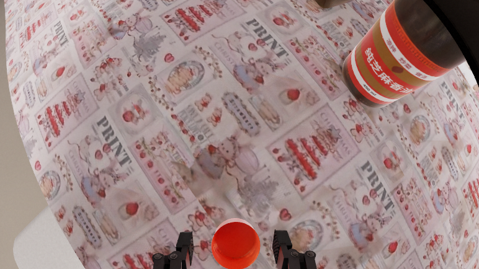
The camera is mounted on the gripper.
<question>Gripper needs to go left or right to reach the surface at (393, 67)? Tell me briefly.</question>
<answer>From what I can see, right.</answer>
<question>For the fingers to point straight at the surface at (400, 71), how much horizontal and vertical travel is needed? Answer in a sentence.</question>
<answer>Shift 4.7 in right and 4.9 in up.</answer>
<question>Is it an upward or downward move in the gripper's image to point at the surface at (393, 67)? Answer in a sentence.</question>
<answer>The gripper should go up.</answer>
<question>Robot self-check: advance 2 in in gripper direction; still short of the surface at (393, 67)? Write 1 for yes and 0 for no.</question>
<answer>0</answer>
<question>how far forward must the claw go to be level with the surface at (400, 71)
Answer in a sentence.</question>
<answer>That'd be 0.6 in.</answer>
